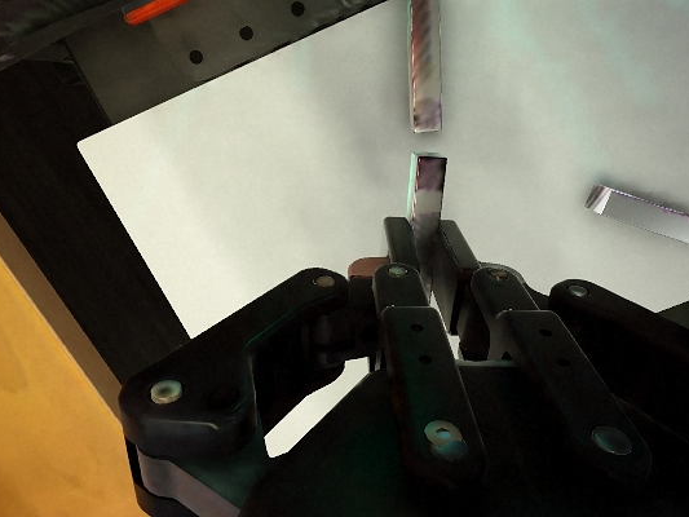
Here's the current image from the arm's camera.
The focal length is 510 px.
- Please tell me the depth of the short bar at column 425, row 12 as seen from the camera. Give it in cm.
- Approx. 21.9 cm
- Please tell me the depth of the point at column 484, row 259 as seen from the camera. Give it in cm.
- Approx. 26.8 cm
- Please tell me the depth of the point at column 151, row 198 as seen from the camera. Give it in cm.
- Approx. 25.2 cm
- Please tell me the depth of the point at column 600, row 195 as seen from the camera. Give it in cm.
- Approx. 24.8 cm
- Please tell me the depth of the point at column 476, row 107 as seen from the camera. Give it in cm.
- Approx. 24.3 cm
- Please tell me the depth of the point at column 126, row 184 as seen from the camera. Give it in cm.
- Approx. 24.9 cm
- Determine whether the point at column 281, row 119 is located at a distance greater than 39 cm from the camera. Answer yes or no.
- No
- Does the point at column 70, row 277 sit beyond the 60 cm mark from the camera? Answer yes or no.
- Yes
